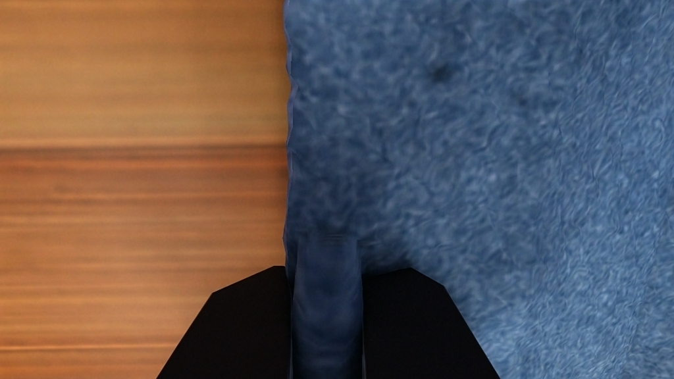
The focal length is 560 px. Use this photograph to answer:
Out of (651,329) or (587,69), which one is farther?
(651,329)

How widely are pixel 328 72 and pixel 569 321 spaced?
6.7 centimetres

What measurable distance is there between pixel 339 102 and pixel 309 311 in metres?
0.025

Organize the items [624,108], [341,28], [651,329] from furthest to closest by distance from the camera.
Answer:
1. [651,329]
2. [624,108]
3. [341,28]

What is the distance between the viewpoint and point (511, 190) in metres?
0.079

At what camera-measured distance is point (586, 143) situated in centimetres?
8.4

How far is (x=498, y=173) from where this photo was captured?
77 mm

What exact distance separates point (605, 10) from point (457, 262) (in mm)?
39

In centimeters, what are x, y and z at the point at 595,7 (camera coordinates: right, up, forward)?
(3.2, 2.3, 6.9)

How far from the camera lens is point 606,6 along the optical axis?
0.071 m

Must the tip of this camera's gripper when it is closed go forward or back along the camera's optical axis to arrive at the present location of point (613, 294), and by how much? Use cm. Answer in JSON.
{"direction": "forward", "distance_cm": 2.0}

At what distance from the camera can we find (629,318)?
0.367 feet

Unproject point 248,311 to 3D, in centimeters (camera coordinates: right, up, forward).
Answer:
(-1.1, -1.6, 7.1)

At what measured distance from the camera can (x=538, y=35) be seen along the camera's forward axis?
69mm

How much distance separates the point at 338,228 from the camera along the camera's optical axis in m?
0.072

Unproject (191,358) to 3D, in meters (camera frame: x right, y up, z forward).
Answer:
(-0.017, -0.019, 0.064)

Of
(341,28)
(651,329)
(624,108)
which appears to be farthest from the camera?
(651,329)

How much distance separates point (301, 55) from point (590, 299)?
0.072 m

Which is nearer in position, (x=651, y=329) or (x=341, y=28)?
(x=341, y=28)

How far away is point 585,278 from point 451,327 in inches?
1.69

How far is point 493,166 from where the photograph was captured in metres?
0.077

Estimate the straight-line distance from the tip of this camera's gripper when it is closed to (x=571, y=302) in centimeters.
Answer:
4.6

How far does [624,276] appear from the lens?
105 mm

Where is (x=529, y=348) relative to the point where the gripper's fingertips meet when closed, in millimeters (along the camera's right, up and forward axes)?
(35, -5, 12)

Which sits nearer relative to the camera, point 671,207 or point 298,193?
point 298,193
